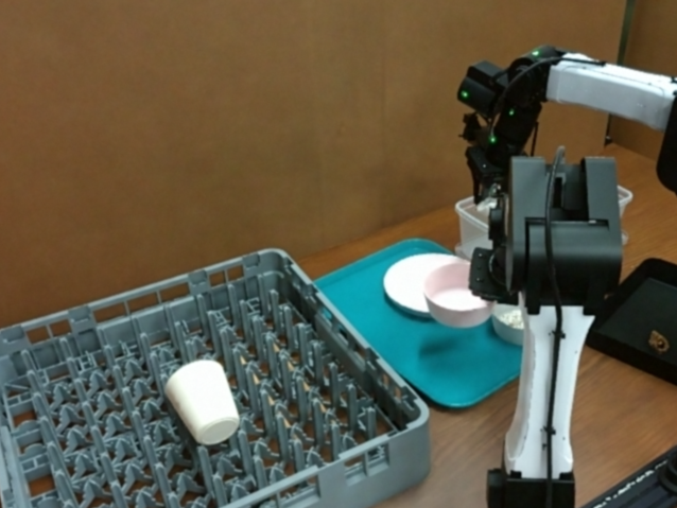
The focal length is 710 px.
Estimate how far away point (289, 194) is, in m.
1.30
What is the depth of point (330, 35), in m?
1.19
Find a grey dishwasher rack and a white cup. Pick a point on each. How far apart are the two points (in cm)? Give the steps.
Grey dishwasher rack: pixel (315, 502), depth: about 85.0 cm
White cup: pixel (206, 420), depth: about 84.6 cm
Offset across the image: about 16.4 cm
Depth offset = 85.0 - 84.6 = 0.4 cm
Distance = sqrt(offset across the image^2 + depth offset^2) = sqrt(16.4^2 + 0.4^2) = 16.4 cm
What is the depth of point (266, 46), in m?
1.14
